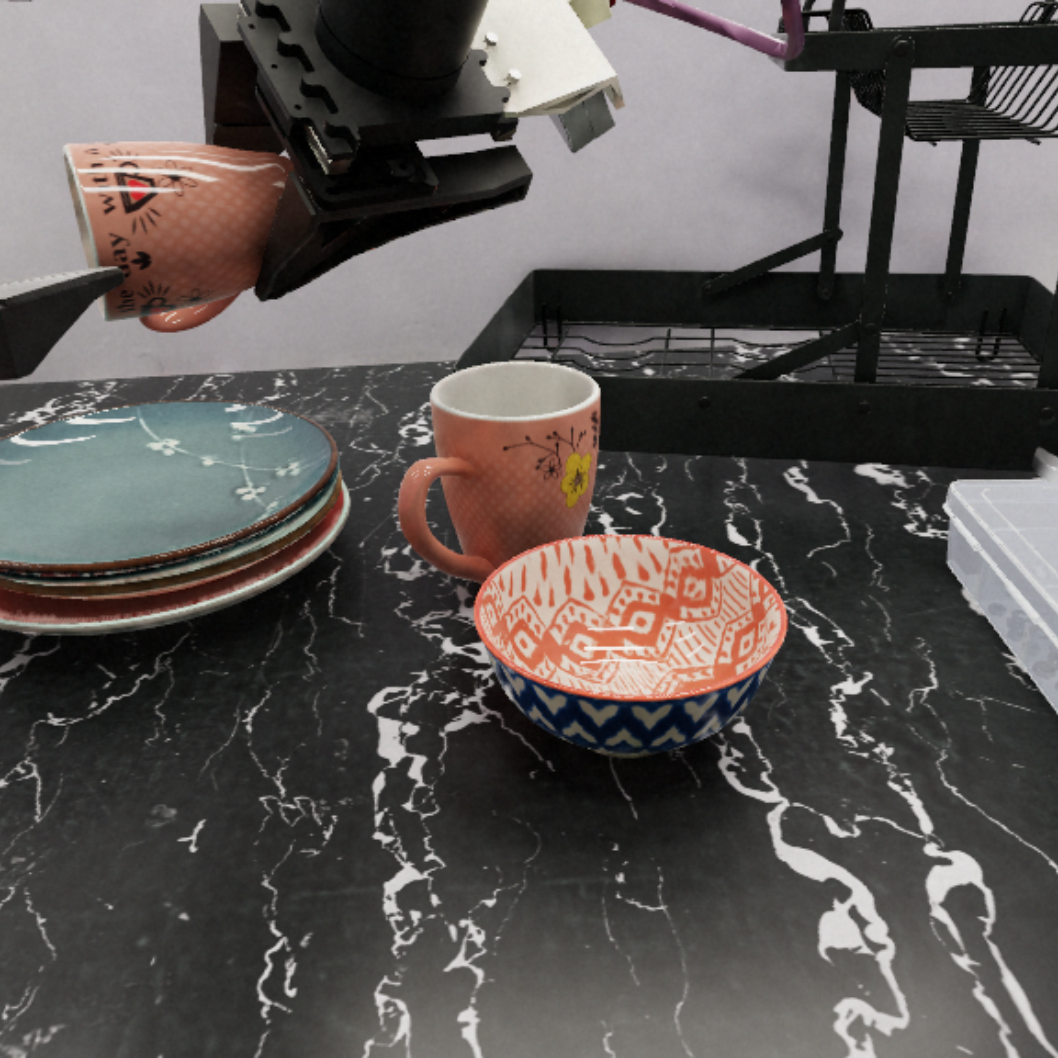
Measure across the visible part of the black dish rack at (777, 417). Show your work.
Physical size ~ 24.7 cm
Edge pixels: (840, 462), (860, 7)
Size in the image = sqrt((860 - 840)**2 + (462 - 7)**2) = 455 px
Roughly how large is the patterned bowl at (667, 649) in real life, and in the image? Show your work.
Physical size ~ 10.5 cm
Edge pixels: (485, 646), (780, 646)
Size in the image = 780 - 485 = 295 px
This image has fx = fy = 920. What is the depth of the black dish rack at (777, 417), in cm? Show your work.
Depth = focal length * physical size / size in the image = 920 * 24.7 / 455 = 49.9 cm
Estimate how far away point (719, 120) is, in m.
0.766
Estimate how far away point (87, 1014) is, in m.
0.274
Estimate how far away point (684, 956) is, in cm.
28.3
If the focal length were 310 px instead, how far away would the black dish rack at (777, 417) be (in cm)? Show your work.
Depth = focal length * physical size / size in the image = 310 * 24.7 / 455 = 16.8 cm
